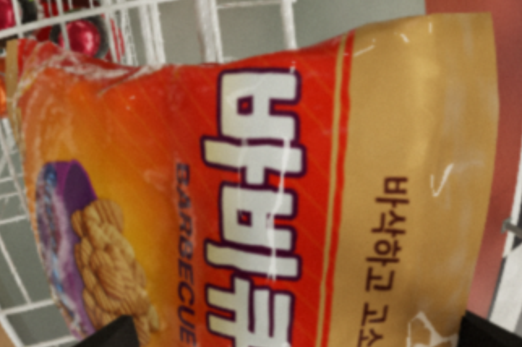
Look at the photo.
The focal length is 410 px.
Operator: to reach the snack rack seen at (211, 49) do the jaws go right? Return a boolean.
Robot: False
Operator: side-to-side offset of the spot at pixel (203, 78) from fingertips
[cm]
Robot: 2 cm left, approximately.
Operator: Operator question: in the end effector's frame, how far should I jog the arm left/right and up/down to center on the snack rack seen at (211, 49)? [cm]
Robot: You'd move 4 cm left and 6 cm up.
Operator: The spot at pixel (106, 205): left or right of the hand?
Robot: Pretty sure it's left.
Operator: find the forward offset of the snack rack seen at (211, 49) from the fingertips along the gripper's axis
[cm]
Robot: About 14 cm, forward only.
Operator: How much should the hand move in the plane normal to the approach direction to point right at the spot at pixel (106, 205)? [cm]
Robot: Go 6 cm left and 3 cm up.
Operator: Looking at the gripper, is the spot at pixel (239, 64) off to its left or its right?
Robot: My answer: left.
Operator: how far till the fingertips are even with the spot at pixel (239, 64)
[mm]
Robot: Around 9 mm forward.
